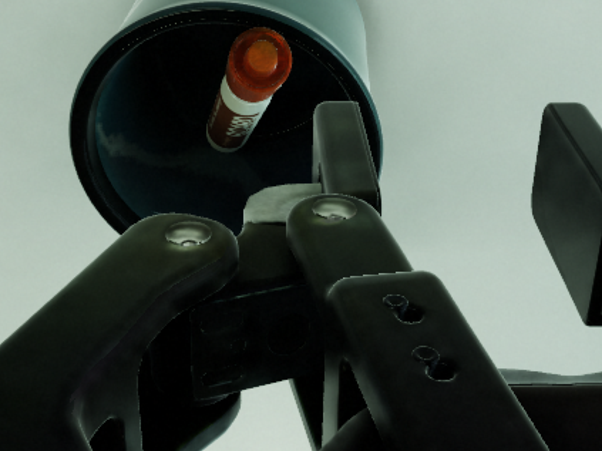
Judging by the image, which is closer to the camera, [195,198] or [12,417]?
[12,417]

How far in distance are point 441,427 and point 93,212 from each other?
386 millimetres

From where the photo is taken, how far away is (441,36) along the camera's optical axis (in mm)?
396

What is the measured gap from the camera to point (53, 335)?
0.099 metres

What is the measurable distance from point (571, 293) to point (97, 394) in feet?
0.270

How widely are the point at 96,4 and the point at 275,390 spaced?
0.723 feet

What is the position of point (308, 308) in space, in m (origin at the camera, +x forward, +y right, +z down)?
(0.121, 0.001, 0.010)

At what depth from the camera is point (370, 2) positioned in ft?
1.277

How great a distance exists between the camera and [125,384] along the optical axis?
101 millimetres

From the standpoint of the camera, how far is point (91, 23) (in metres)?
0.399

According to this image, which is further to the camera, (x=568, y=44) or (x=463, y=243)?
(x=463, y=243)

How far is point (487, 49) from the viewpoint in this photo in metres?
0.398

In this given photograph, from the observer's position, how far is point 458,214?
0.443 metres

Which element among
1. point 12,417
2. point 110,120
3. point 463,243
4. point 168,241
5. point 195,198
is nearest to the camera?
point 12,417

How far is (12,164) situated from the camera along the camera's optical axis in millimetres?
438

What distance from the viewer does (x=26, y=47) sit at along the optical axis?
1.332 ft

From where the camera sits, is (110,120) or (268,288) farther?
(110,120)

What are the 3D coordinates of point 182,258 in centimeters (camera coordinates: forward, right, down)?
(11.2, -1.4, 0.4)

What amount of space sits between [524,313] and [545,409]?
390 mm

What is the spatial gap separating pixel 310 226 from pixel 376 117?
0.654 ft

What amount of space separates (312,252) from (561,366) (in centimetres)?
40.4

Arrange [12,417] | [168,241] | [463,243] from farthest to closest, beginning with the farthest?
1. [463,243]
2. [168,241]
3. [12,417]

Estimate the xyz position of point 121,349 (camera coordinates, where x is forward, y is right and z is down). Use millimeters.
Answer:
(99, -18, 12)
